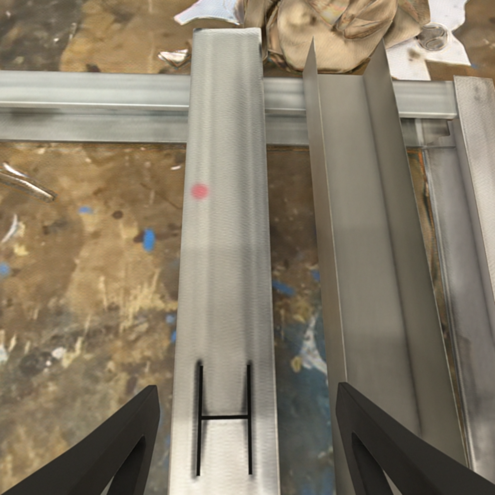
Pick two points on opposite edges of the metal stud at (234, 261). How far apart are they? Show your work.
Real span ≈ 5.0 cm
Edge pixels: (180, 261), (270, 261)
Span in pixels = 270 − 180 = 90 px
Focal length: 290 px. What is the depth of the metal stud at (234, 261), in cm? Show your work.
Depth = focal length × real span ÷ span in pixels = 290 × 5.0 ÷ 90 = 16.1 cm
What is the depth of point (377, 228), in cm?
20.5
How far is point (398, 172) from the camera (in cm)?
19.4
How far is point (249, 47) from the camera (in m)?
0.206
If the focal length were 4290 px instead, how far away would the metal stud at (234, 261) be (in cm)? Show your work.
Depth = focal length × real span ÷ span in pixels = 4290 × 5.0 ÷ 90 = 238.3 cm
